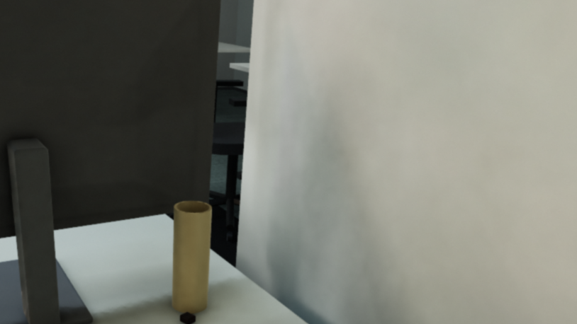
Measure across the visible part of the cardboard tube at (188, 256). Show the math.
Physical size ≈ 4.5 cm
Endpoints: (173, 256), (209, 257)
Size in pixels = √((209 − 173)² + (257 − 256)²) = 36 px
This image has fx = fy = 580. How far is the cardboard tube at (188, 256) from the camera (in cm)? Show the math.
Distance = focal length × physical size ÷ size in pixels = 580 × 4.5 ÷ 36 = 72.5 cm
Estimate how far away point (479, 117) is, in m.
0.506
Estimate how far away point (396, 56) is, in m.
0.579
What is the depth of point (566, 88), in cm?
43.6
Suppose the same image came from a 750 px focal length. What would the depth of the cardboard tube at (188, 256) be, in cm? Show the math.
Distance = focal length × physical size ÷ size in pixels = 750 × 4.5 ÷ 36 = 93.8 cm
